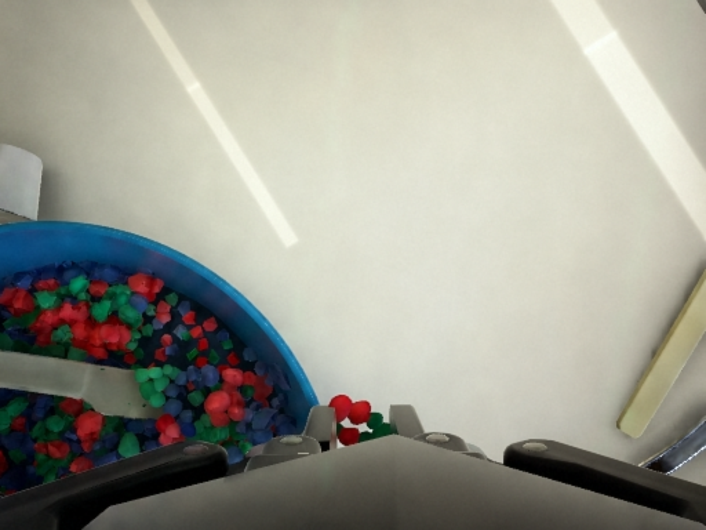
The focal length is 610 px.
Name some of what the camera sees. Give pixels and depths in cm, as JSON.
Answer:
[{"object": "plastic knife", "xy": [106, 392], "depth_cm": 20.5}, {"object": "pale yellow spoon", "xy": [636, 421], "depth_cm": 24.3}, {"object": "blue bowl", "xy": [168, 264], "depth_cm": 19.1}]

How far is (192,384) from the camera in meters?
0.211

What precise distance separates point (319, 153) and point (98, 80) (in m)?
0.095

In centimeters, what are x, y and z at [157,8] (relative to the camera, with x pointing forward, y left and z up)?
(25.0, 8.0, 10.5)

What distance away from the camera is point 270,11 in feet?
0.820

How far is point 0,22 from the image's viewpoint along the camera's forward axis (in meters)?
0.251

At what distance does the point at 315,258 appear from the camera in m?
0.248

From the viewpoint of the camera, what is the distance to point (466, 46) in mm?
249

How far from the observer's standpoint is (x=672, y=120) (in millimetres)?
248

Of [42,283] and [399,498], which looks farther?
[42,283]

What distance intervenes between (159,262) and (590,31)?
0.630ft

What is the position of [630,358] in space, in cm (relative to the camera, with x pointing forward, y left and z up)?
(24.7, -11.2, -3.7)

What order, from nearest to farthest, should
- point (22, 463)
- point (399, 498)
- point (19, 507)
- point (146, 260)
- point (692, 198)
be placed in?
point (399, 498), point (19, 507), point (146, 260), point (22, 463), point (692, 198)

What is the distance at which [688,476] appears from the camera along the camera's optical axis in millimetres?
246

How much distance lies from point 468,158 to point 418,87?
0.035 metres

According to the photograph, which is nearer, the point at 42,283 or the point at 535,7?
the point at 42,283

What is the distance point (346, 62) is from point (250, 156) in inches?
2.16

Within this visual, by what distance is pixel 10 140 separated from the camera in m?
0.250
